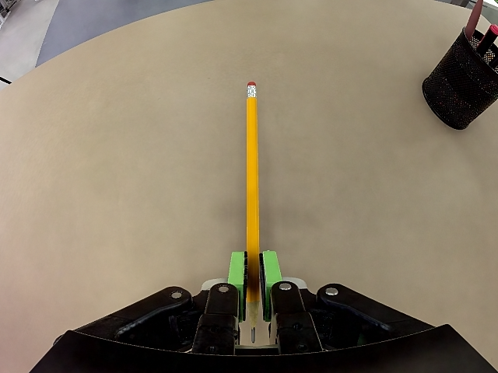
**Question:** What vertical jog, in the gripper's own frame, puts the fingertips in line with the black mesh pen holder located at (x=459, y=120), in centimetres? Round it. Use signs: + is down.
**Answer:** -11

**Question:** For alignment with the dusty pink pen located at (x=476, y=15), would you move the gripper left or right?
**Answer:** right

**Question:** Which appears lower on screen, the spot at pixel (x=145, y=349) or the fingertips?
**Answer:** the spot at pixel (x=145, y=349)

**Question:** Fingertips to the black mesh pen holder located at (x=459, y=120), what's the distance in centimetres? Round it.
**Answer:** 28

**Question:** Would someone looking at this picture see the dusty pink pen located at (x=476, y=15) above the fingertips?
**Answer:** yes

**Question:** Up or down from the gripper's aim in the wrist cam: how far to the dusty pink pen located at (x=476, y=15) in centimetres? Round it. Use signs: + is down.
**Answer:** -21

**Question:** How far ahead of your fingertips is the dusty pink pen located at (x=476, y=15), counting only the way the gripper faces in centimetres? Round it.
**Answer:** 3

